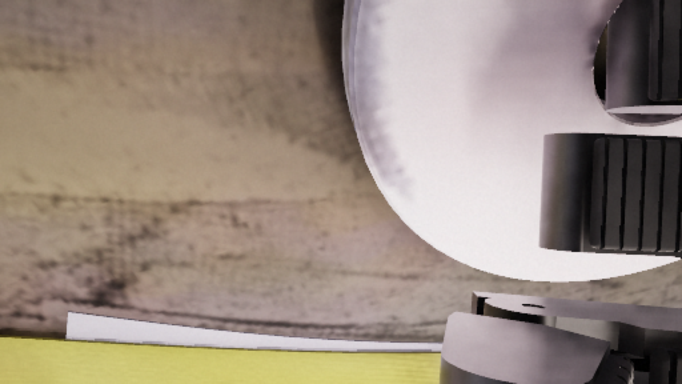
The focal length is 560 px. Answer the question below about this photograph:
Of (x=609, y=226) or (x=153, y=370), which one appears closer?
(x=609, y=226)

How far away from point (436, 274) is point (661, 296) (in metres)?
0.084

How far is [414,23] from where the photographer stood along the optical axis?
0.112m

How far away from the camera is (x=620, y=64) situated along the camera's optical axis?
0.118m

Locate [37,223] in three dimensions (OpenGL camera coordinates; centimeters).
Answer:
(-8.3, -0.9, -15.3)

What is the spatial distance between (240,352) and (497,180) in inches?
4.05

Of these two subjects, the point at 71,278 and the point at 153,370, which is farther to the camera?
the point at 153,370

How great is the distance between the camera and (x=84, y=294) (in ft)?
0.556

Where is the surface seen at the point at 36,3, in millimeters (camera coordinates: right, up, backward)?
(-65, 40, -121)

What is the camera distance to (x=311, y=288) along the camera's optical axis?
0.178m

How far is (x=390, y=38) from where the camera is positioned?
0.113m

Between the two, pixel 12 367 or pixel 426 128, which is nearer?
pixel 426 128

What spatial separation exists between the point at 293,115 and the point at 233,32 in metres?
0.025

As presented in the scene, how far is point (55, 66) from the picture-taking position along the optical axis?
12.9 cm

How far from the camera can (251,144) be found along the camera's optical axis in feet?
0.478

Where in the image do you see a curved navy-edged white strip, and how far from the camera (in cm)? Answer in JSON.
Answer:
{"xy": [77, 323], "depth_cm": 17.4}

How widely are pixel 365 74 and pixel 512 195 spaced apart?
0.174ft

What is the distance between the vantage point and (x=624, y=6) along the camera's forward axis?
0.384ft
